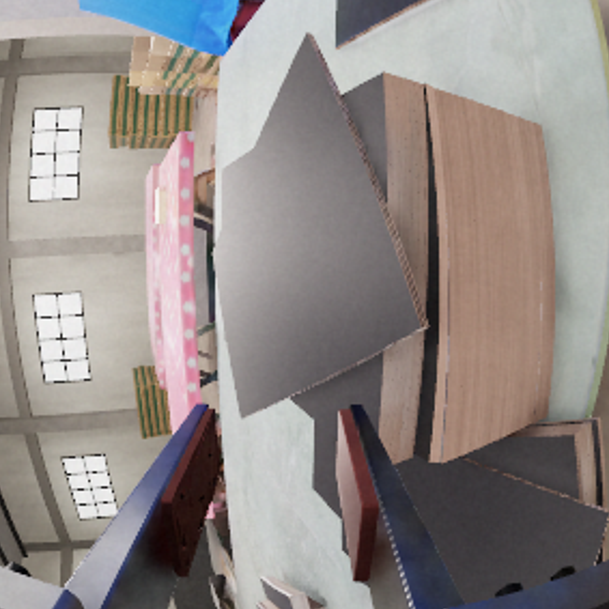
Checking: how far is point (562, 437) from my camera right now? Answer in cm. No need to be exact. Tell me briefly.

Relative to the camera, point (562, 437) sits at a depth of 24 centimeters.

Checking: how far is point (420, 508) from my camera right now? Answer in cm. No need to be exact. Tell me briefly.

Relative to the camera, point (420, 508) sits at a depth of 38 centimeters.

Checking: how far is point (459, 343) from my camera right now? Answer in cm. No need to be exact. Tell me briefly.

Relative to the camera, point (459, 343) sits at a depth of 24 centimeters.

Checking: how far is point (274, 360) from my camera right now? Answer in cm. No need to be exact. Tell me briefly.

Relative to the camera, point (274, 360) sits at a depth of 38 centimeters.

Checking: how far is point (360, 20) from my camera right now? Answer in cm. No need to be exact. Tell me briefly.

Relative to the camera, point (360, 20) sits at a depth of 46 centimeters.

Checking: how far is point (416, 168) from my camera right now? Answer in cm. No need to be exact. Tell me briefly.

Relative to the camera, point (416, 168) sits at a depth of 22 centimeters.

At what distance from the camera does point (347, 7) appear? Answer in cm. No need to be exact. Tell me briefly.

Point (347, 7) has a depth from the camera of 49 centimeters.

